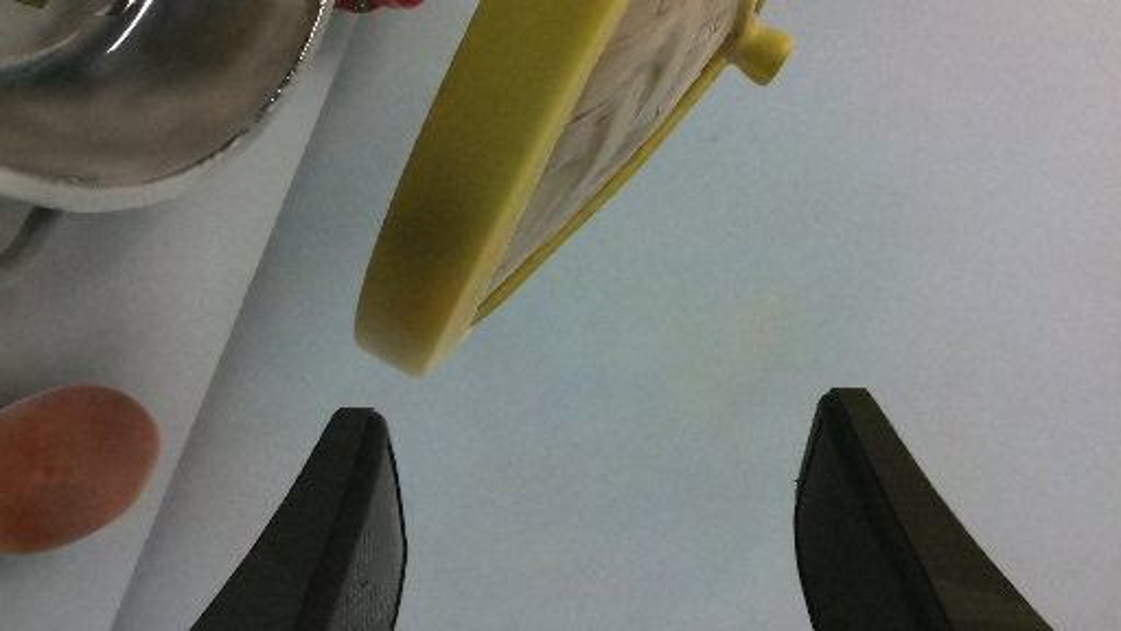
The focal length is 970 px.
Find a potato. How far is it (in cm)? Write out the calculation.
Location: (60, 432)
Edges: (81, 383), (81, 538)
Apparent size = 538 − 383 = 155 px
Physical size ≈ 6.3 cm
Distance = focal length × physical size ÷ apparent size = 970 × 6.3 ÷ 155 = 39.4 cm
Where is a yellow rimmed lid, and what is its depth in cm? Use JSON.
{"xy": [504, 117], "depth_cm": 13.9}
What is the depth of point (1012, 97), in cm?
48.1
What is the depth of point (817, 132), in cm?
49.8
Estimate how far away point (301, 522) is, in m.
0.095
